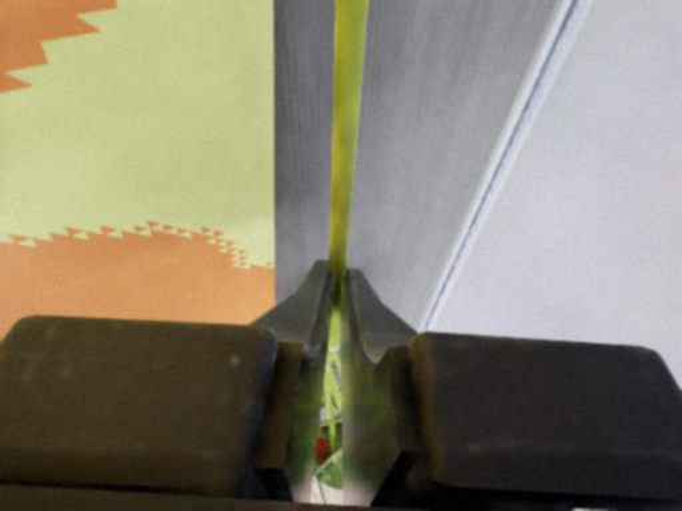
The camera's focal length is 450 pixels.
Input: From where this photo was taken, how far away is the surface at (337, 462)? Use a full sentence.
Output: Along the camera's viewing axis, the surface at (337, 462) is 10.7 inches out.
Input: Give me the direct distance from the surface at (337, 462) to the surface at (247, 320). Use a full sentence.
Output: The estimated distance from the surface at (247, 320) to the surface at (337, 462) is 5.1 inches.
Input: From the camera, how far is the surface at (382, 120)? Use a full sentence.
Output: In camera coordinates, the surface at (382, 120) has a depth of 6.2 inches.
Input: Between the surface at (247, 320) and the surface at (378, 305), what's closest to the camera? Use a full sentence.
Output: Comparing the surface at (247, 320) and the surface at (378, 305), the smaller distance from the camera belongs to the surface at (378, 305).
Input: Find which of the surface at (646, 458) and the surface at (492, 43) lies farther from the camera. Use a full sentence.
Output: Between the surface at (492, 43) and the surface at (646, 458), the one that lies farther from the camera is the surface at (492, 43).
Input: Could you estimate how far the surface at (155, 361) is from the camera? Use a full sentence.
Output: The surface at (155, 361) sits 1.3 inches from the camera.
